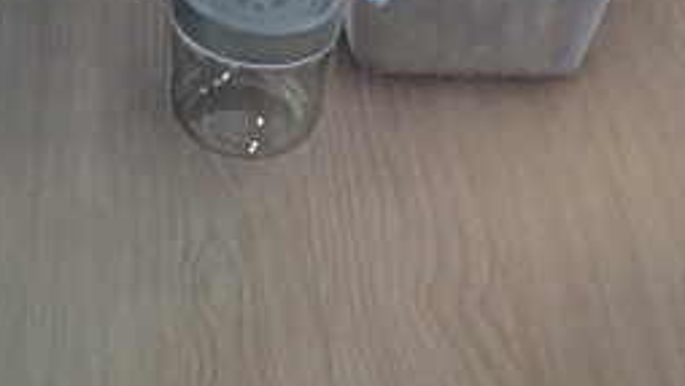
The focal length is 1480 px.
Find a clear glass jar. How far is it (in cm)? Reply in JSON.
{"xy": [262, 95], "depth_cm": 68.1}
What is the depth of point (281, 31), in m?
0.660
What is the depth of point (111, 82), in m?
0.740
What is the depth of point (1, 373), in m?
0.598
